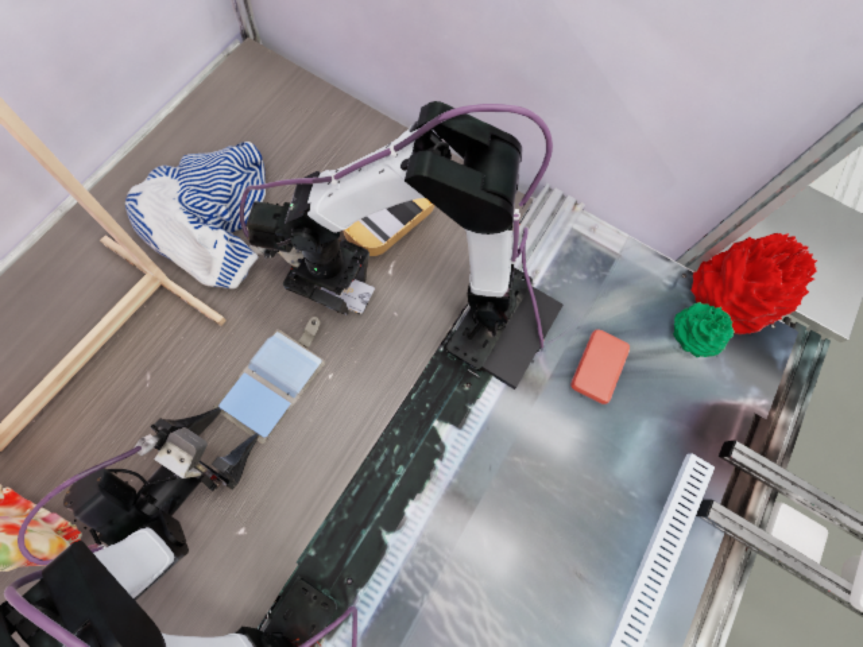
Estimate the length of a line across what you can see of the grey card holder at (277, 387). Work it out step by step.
Real span ≈ 21.5 cm
Opposite edges: (237, 426), (320, 322)
Span in the image = √((320 − 237)² + (426 − 322)²) = 133 px
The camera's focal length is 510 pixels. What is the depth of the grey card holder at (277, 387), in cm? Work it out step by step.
Depth = focal length × real span / span in the image = 510 × 21.5 / 133 = 82.4 cm
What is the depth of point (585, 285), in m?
0.958
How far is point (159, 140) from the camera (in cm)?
99.2
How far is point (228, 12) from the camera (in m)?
1.069
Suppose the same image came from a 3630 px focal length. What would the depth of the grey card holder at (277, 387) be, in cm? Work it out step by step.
Depth = focal length × real span / span in the image = 3630 × 21.5 / 133 = 586.8 cm
